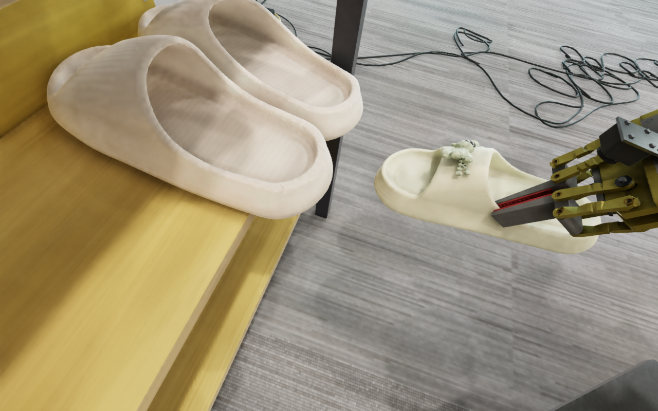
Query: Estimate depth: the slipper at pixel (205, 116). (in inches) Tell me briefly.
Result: 11.1 inches from the camera.
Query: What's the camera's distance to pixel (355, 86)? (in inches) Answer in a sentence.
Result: Pixel (355, 86) sits about 12.3 inches away.
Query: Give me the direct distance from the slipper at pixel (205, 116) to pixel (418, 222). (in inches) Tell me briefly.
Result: 18.9 inches
